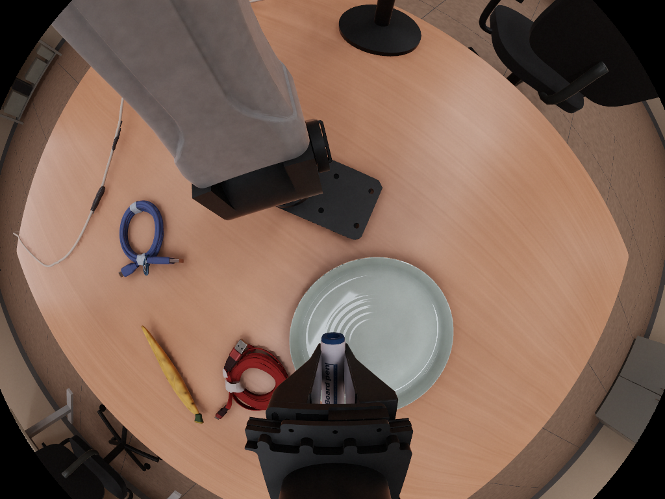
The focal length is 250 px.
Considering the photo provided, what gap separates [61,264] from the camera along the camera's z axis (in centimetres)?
26.7

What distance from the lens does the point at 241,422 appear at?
0.883 feet

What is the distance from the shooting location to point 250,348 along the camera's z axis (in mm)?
261

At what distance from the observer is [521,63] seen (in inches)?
19.85

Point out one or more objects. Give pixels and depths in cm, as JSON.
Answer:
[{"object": "coiled red usb cable", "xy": [276, 371], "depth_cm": 25.5}, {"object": "coiled blue usb cable", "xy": [156, 246], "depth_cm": 25.3}]

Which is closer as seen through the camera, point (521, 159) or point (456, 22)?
point (521, 159)

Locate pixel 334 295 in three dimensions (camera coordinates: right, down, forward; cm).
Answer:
(0.2, 4.8, 25.8)

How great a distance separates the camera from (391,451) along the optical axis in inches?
3.39

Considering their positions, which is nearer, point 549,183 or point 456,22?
point 549,183

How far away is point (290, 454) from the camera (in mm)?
86

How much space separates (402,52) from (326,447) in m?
0.40

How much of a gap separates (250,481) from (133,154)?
553 mm

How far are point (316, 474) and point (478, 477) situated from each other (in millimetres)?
483

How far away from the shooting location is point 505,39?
1.647ft

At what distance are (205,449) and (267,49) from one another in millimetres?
485

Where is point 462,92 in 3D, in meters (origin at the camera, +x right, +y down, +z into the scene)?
(0.176, -0.212, 0.257)

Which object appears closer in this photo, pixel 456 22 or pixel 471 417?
pixel 471 417

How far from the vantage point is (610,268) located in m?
0.26
